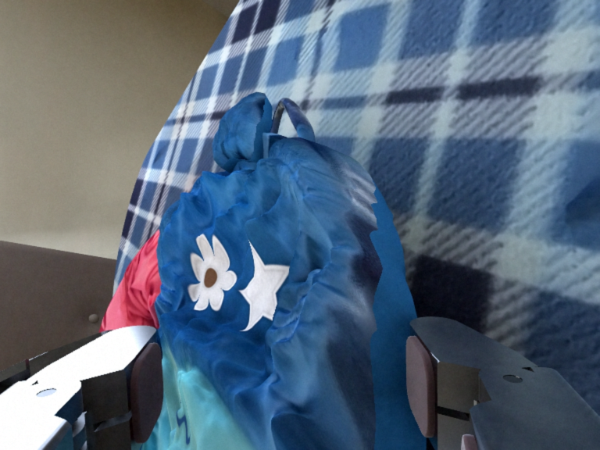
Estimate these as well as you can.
- In this picture, how far from the camera is point (x=155, y=355), in centimeters?
= 15.5
- In this picture, how far from the camera is point (x=537, y=39), in centimeters?
= 21.2
- In this picture, how far from the camera is point (x=81, y=154), in centimeters?
= 110.5
- In this picture, how far from the camera is point (x=9, y=194), in centimeters?
= 90.0
- In this picture, how far from the camera is point (x=204, y=288), in centimeters?
= 30.1
- In this picture, how far from the camera is point (x=105, y=371), in centimeters?
= 12.9
- Would point (x=219, y=156) be more than 60 cm from the camera in this shot? (yes/no)
= No
